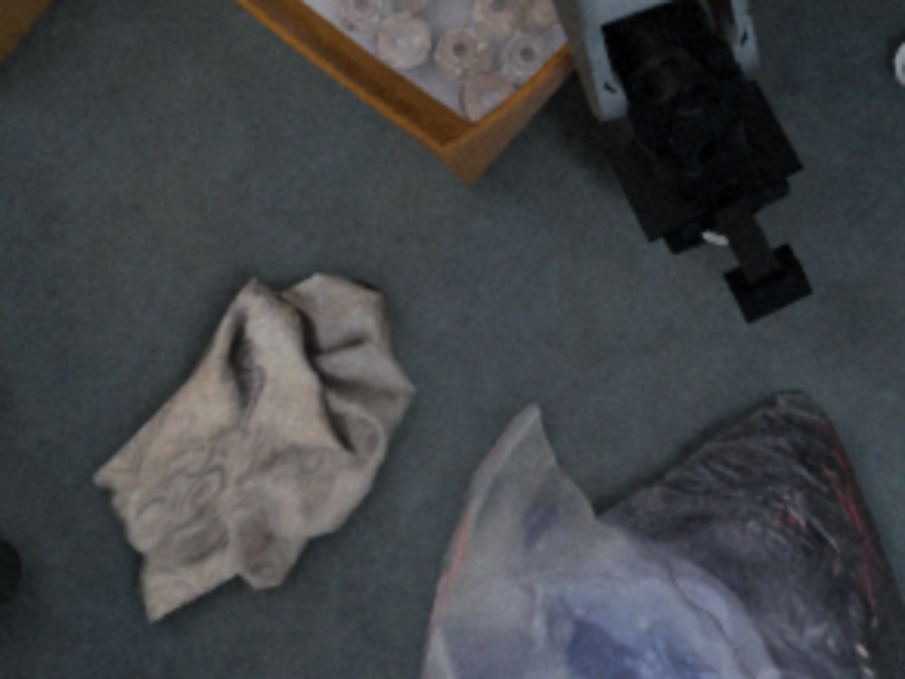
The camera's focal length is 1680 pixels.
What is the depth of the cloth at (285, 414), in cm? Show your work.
Physical size: about 24.6 cm
Edge pixels: (142, 595), (383, 291)
Size in pixels = sqrt((383 - 142)^2 + (595 - 291)^2) = 388 px
Depth = focal length * physical size / size in pixels = 1680 * 24.6 / 388 = 106.5 cm
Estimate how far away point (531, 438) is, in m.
1.085
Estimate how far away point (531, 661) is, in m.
1.004
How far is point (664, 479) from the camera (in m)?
1.076
